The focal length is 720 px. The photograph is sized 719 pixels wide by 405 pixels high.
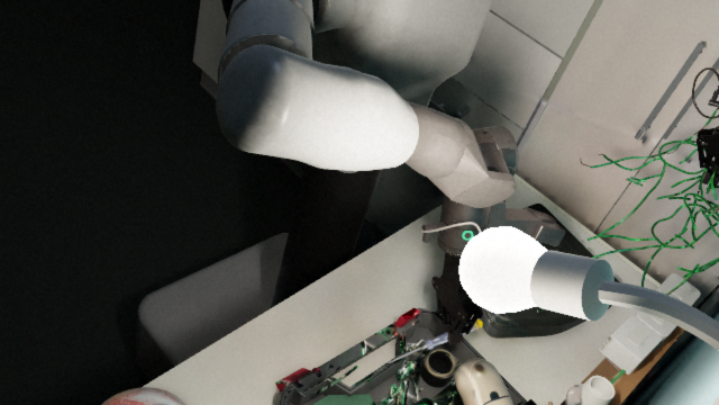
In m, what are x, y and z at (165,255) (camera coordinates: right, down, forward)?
(-0.549, 0.151, 2.031)

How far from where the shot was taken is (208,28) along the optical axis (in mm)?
2385

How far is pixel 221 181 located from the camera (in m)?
2.299

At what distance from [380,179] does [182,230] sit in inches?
23.76

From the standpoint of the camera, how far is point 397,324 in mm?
1040

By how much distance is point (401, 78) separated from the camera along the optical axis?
989 mm

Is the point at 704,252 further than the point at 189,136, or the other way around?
the point at 189,136

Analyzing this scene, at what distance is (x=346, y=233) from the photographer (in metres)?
1.281

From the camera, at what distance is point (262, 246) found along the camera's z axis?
1.793 meters

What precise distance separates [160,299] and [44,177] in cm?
77.8

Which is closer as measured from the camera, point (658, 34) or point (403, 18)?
point (403, 18)

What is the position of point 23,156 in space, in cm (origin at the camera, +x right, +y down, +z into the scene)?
(-102.1, -13.8, 217.3)

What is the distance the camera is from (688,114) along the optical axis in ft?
4.535

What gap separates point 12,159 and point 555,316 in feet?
5.681

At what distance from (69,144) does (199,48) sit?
0.543 metres

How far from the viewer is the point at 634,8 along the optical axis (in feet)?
4.498

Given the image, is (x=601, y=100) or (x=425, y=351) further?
(x=601, y=100)

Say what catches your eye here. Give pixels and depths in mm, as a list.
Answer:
- beige ring [442, 379]: 1007 mm
- slim screwdriver [438, 340]: 958 mm
